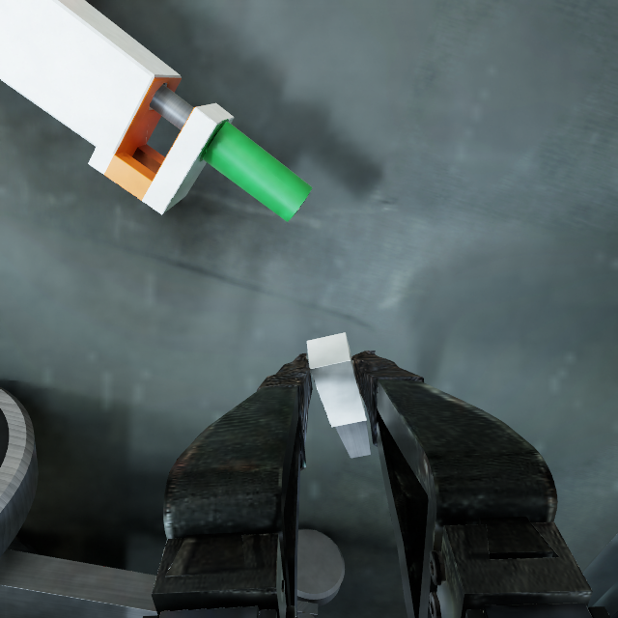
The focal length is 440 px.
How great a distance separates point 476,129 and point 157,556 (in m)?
0.331

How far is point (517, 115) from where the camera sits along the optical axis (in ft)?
0.567

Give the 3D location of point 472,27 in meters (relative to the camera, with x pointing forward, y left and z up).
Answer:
(0.160, -0.060, 0.102)

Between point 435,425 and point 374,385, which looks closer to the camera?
point 435,425

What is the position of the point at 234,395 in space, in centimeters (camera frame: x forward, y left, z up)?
(24.3, 4.1, -4.8)

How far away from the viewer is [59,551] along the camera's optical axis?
31.6 cm

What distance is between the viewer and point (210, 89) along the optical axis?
6.87 inches

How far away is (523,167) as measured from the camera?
181mm

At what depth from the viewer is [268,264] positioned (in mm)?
207

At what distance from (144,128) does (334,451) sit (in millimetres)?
195

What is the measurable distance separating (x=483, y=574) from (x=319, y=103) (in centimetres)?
16.4

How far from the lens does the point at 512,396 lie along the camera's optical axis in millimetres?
233

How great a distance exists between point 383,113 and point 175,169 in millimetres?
88

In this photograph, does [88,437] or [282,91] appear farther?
[88,437]

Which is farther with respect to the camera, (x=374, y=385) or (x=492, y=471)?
(x=374, y=385)

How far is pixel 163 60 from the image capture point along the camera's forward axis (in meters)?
0.171

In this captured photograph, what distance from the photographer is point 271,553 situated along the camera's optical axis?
0.068m
